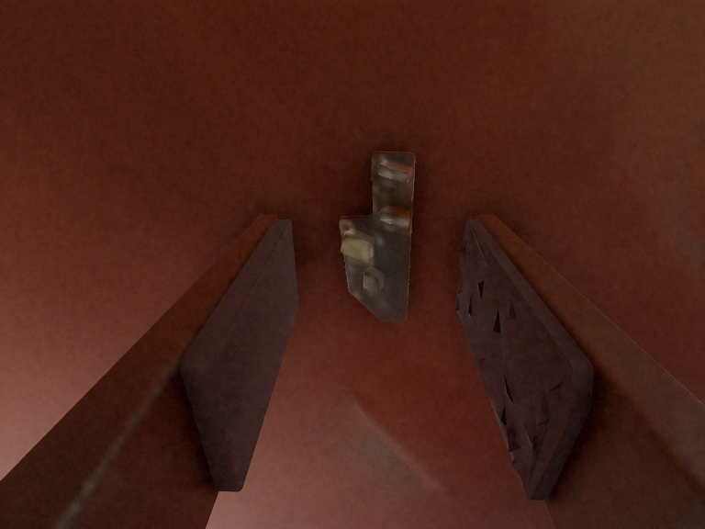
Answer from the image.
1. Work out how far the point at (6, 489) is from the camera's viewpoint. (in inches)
Approx. 1.0 inches.
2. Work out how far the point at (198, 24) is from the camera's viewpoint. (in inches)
Approx. 2.7 inches.
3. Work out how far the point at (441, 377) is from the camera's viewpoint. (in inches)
Approx. 4.1 inches.
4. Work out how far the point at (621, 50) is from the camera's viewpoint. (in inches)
Approx. 2.6 inches.
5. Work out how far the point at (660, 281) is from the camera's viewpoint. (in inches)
Approx. 3.4 inches.
